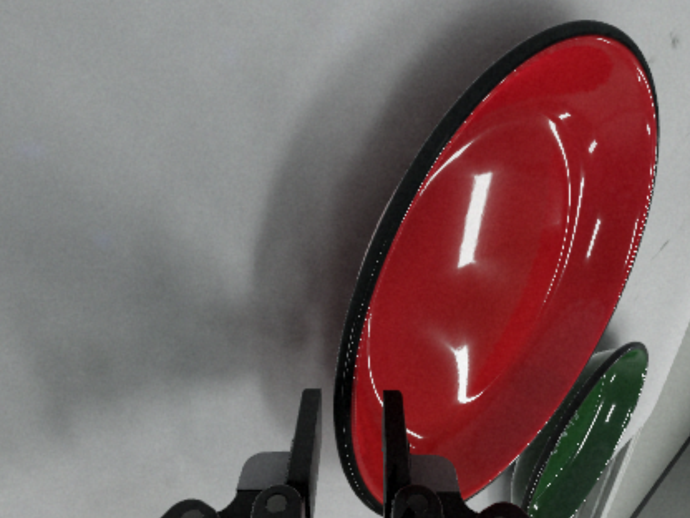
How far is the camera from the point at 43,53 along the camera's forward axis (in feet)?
0.324

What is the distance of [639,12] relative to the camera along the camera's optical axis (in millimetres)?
249

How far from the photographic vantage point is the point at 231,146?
5.11 inches

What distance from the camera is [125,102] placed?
0.111 metres

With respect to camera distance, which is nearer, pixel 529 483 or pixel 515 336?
pixel 515 336

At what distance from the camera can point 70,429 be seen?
0.417 ft

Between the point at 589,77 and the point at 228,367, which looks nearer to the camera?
the point at 228,367

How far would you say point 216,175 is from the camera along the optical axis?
130mm

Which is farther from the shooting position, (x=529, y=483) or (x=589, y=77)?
(x=529, y=483)

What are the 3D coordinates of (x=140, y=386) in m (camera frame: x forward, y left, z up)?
(0.136, 0.062, -0.039)

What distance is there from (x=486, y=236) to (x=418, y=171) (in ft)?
0.348

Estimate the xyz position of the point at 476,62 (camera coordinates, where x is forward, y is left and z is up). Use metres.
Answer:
(0.181, -0.055, 0.079)

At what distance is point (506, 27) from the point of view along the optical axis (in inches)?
7.28

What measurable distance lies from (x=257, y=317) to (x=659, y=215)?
40.1cm

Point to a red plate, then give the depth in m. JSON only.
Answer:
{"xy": [529, 301], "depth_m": 0.280}

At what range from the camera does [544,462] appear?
328 mm

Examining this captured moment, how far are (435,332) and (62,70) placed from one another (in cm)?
18.0

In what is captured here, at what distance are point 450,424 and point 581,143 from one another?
0.178 meters
